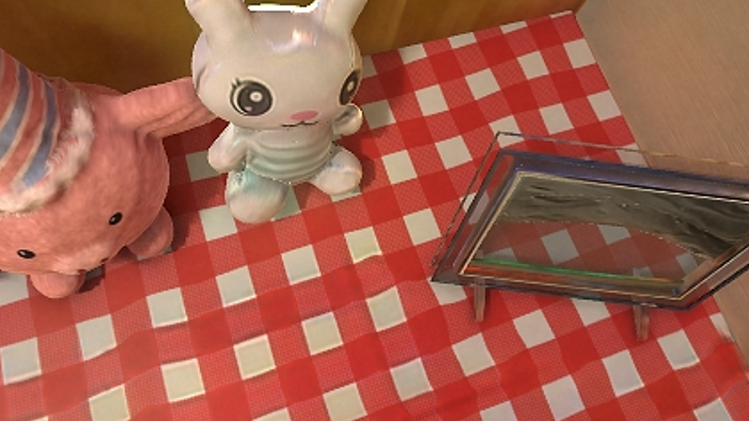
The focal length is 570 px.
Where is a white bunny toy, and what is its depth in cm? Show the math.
Location: (284, 145)
Opposite edges: (201, 100), (356, 90)
Apparent size = √((356 - 201)² + (100 - 90)²) = 155 px
Real size ≈ 10.4 cm
Depth = focal length · real size / apparent size = 570 · 10.4 / 155 = 38.2 cm
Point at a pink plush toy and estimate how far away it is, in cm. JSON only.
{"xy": [56, 189], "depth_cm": 32.6}
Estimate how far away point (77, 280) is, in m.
0.405
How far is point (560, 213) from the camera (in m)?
0.366
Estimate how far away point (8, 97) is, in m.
0.302
